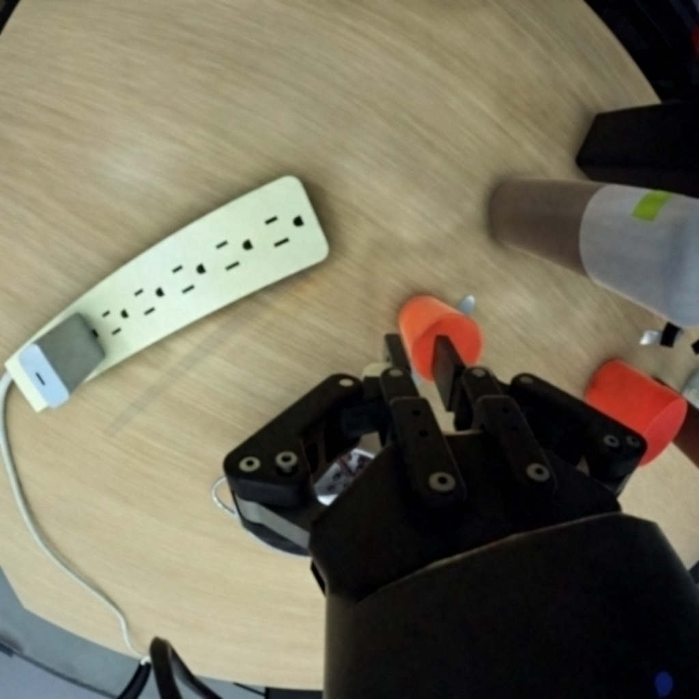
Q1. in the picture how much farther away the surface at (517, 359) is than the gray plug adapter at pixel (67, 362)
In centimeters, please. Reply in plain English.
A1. Close to 10.1 centimeters.

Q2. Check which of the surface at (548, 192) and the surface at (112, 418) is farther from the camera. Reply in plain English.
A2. Farther: the surface at (112, 418)

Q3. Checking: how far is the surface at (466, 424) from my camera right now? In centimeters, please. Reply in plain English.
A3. 12.9 centimeters.

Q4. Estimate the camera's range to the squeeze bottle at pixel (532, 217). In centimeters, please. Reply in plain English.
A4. 14.8 centimeters.

